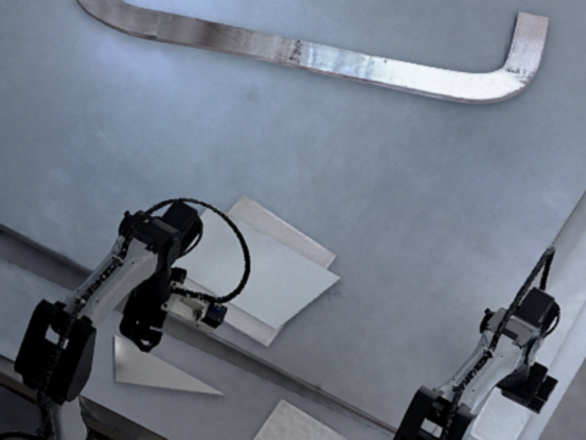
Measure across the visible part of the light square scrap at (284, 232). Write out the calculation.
Real size: about 19.2 cm
Edges: (235, 204), (333, 260)
Apparent size = sqrt((333 - 235)^2 + (260 - 204)^2) = 113 px
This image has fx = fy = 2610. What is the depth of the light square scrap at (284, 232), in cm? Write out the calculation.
Distance = focal length * real size / apparent size = 2610 * 19.2 / 113 = 443.5 cm
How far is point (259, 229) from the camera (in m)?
4.29
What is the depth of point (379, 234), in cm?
431.1
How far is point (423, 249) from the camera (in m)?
4.30
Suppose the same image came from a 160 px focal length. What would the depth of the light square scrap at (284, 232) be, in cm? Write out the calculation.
Distance = focal length * real size / apparent size = 160 * 19.2 / 113 = 27.2 cm
